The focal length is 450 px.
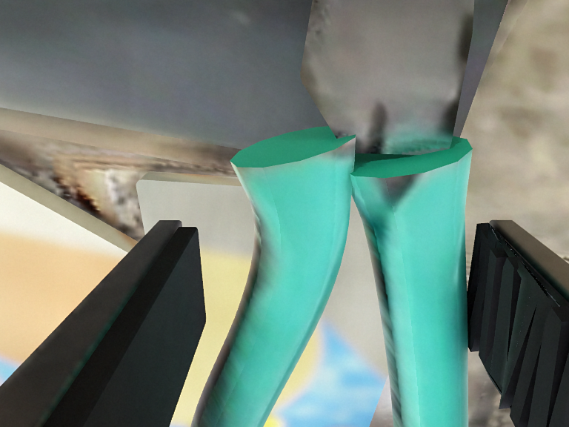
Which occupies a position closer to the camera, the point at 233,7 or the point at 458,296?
the point at 458,296

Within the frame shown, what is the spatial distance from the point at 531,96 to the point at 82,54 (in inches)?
5.18

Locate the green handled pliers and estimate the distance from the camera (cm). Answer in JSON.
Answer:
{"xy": [403, 119], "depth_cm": 6.2}

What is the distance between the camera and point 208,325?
15.4cm

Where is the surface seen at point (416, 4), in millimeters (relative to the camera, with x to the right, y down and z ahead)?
(17, -27, 57)

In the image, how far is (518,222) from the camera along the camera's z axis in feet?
0.501

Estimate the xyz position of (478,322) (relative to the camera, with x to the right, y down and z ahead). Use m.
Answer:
(0.032, 0.018, 0.071)

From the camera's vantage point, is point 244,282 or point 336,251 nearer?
point 336,251

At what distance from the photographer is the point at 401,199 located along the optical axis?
0.060 meters

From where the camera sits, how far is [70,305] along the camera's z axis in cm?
15.0

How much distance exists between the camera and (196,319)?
75 millimetres

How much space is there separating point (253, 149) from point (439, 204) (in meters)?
0.030

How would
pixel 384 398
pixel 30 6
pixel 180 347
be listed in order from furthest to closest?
1. pixel 384 398
2. pixel 30 6
3. pixel 180 347

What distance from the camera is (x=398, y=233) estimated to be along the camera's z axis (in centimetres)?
6.3

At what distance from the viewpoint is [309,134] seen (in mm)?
72

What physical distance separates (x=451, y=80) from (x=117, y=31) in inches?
3.65

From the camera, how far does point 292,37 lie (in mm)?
119
